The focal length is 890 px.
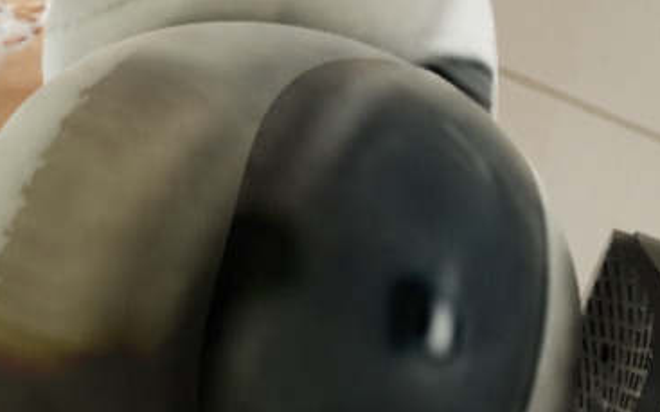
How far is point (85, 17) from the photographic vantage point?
0.420 ft

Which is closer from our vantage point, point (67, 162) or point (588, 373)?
point (67, 162)

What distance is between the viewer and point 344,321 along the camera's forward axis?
76 mm

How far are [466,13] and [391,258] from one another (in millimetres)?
66

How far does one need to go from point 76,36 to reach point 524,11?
894 mm

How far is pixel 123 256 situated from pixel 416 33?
0.195ft

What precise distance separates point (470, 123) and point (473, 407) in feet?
0.099

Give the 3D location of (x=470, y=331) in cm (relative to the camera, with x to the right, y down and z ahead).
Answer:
(1.3, 1.1, 8.1)

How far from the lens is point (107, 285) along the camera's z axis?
0.078 m

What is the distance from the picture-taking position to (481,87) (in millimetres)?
133

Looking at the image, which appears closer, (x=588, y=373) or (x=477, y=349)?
(x=477, y=349)

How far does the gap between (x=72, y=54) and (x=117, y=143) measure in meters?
0.051

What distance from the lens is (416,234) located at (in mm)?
81

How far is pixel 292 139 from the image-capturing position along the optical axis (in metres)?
0.081

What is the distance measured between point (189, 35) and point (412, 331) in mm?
40

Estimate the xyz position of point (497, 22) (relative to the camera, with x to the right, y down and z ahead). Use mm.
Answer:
(172, -190, 953)

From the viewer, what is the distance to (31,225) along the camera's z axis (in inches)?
3.26

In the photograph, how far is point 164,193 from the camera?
79 mm

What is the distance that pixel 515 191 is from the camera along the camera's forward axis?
93 mm

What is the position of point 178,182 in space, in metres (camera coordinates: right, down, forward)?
(-0.014, -0.002, 0.079)
